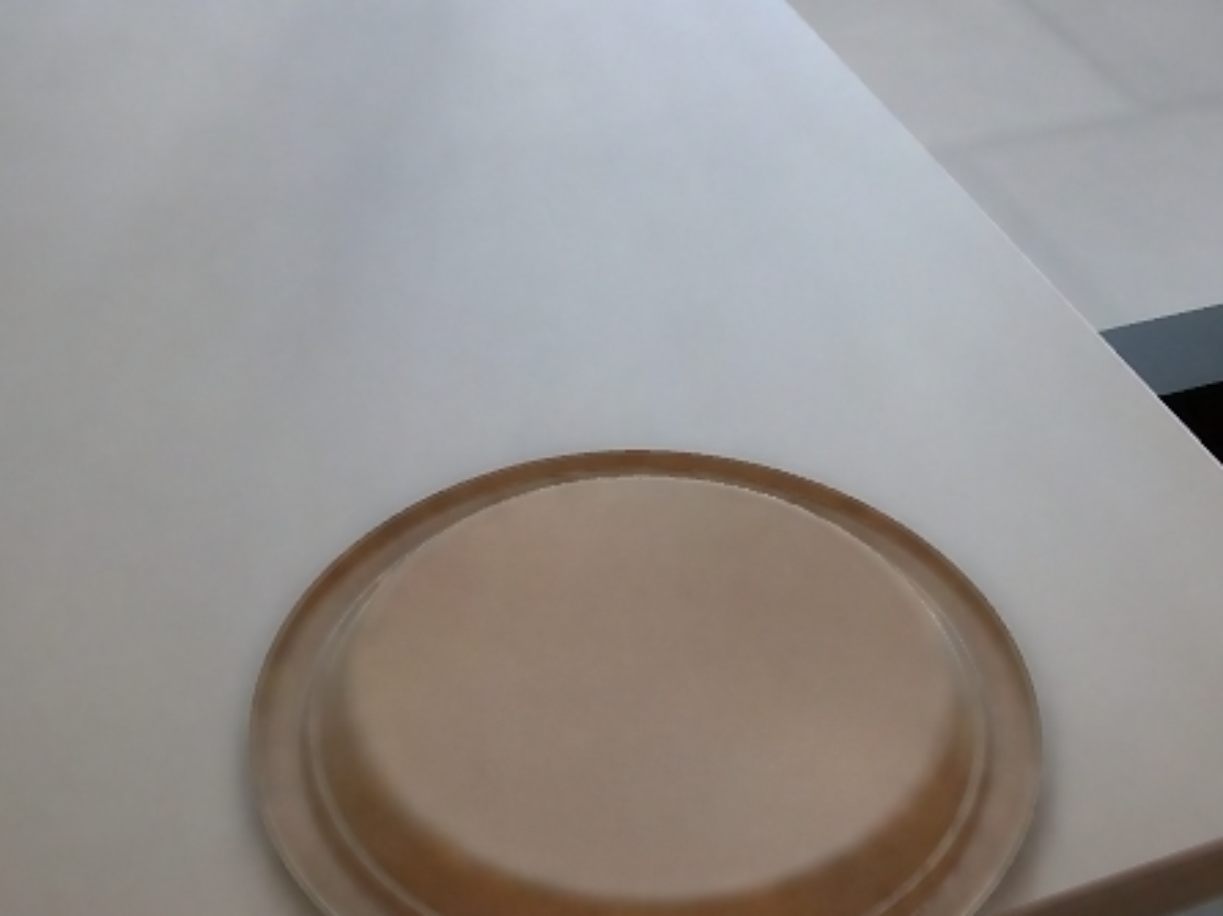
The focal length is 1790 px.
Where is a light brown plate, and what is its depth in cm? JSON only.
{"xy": [437, 766], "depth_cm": 48.2}
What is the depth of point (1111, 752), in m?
0.529
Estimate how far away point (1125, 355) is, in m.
1.719
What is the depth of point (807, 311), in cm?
67.9
